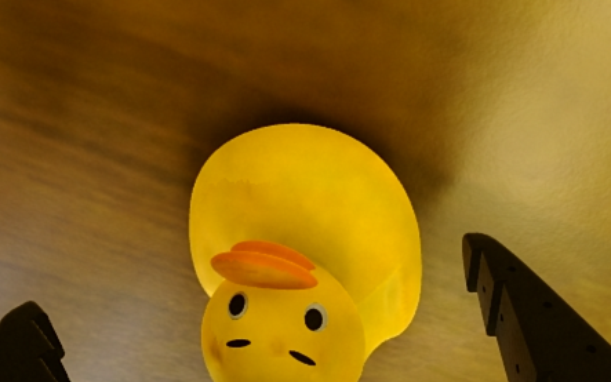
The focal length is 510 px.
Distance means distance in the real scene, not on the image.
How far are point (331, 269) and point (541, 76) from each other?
5.7 centimetres

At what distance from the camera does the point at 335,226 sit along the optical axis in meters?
0.093

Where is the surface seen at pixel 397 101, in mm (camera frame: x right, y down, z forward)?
(20, -19, 106)

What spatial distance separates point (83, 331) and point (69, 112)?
7.5 centimetres

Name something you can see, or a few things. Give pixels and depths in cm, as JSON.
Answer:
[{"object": "yellow duck toy", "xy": [323, 215], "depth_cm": 9.3}]

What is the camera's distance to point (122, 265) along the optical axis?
146mm

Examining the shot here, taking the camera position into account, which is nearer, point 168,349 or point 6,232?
point 6,232

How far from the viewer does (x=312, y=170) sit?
0.093 metres

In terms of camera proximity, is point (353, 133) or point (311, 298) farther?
point (353, 133)

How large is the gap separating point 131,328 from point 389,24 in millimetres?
117

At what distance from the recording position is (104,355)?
0.170m

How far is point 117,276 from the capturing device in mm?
149

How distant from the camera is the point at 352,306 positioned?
0.287 ft

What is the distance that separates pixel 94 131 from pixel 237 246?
0.055 meters

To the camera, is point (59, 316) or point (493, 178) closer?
point (493, 178)

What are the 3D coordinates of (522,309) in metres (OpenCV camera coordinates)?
(0.036, 0.019, 0.082)

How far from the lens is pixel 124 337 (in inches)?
6.46

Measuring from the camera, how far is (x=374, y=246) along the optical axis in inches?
3.77
